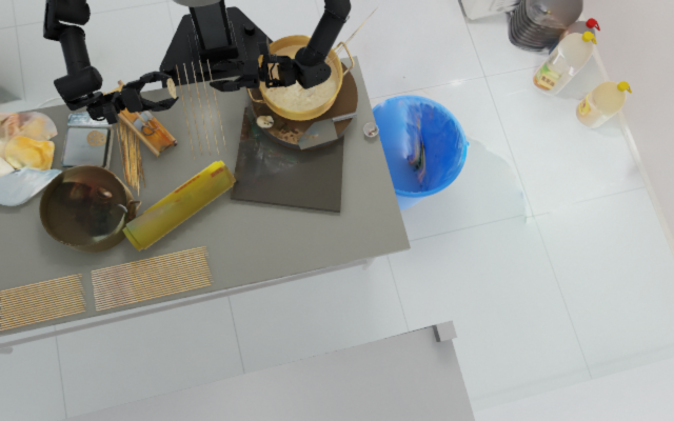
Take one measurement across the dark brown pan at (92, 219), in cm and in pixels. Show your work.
Physical size ≈ 29.2 cm
Opposite edges: (68, 246), (107, 169)
Apparent size = √((107 − 68)² + (246 − 169)²) = 86 px
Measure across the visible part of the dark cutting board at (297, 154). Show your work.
Physical size ≈ 39.0 cm
Opposite edges: (239, 146), (343, 162)
Apparent size = √((343 − 239)² + (162 − 146)²) = 105 px
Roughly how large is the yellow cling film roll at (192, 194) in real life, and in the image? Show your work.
Physical size ≈ 40.8 cm
Opposite edges: (130, 240), (228, 169)
Apparent size = √((228 − 130)² + (240 − 169)²) = 121 px
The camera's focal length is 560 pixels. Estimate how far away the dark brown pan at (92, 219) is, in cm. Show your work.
Depth = focal length × physical size / apparent size = 560 × 29.2 / 86 = 190.1 cm
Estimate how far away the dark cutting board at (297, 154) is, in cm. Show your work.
Depth = focal length × physical size / apparent size = 560 × 39.0 / 105 = 208.0 cm
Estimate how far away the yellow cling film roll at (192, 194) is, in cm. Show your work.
Depth = focal length × physical size / apparent size = 560 × 40.8 / 121 = 188.8 cm
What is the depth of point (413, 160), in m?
2.90
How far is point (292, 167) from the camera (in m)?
2.05
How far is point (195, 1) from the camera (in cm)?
185.0
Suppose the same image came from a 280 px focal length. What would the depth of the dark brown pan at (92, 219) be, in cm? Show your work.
Depth = focal length × physical size / apparent size = 280 × 29.2 / 86 = 95.1 cm
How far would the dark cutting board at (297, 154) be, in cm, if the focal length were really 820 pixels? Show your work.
Depth = focal length × physical size / apparent size = 820 × 39.0 / 105 = 304.6 cm
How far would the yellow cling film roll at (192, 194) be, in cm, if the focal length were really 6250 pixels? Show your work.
Depth = focal length × physical size / apparent size = 6250 × 40.8 / 121 = 2107.4 cm
